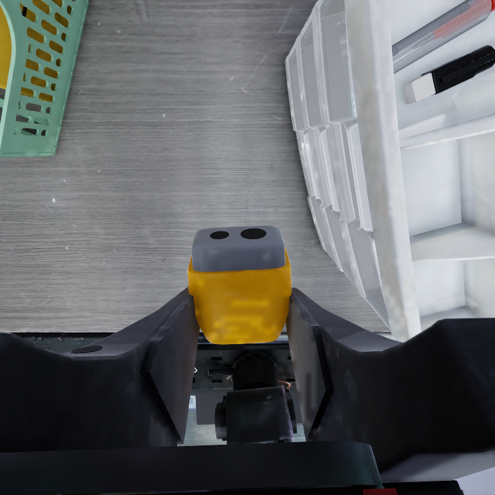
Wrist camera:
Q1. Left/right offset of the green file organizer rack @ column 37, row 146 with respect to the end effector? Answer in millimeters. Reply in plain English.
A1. Compared with the fingertips, the green file organizer rack @ column 37, row 146 sits off to the side by 215 mm left.

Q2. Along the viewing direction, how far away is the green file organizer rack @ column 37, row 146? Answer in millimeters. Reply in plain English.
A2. From the look of it, the green file organizer rack @ column 37, row 146 is 325 mm from the camera.

